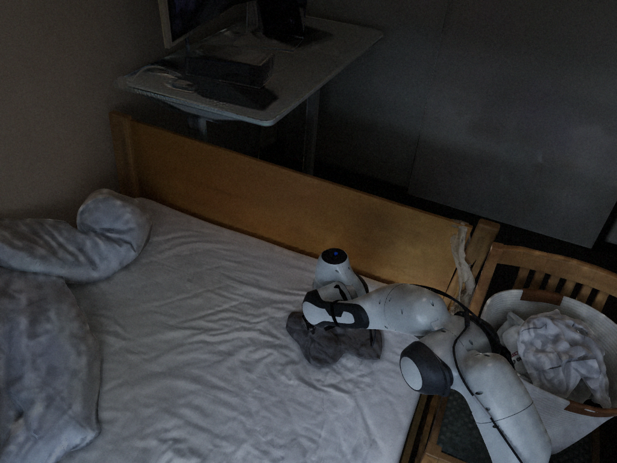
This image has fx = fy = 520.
Could you estimate how far the white cloth at (546,357) is from the camera?
Roughly 1.38 meters
Could you estimate how far the surface at (592,359) is from the camera?
Roughly 1.37 meters
3.5 meters — is the surface at (110,460) closer than that to the camera? Answer yes or no.
Yes
Ranking the wooden chair at (575,270) and the surface at (223,257) by distance from the camera, which comes out farther?
The surface at (223,257)
Which is the more faraway one, the surface at (14,378) or the surface at (299,266)?
The surface at (299,266)
I'd like the distance from the camera to the surface at (358,279).
Roughly 1.39 meters
I'd like to know the distance between the surface at (592,359) and the white cloth at (546,357).
Roughly 0.12 meters
distance from camera to the surface at (334,431)?
Roughly 1.53 meters
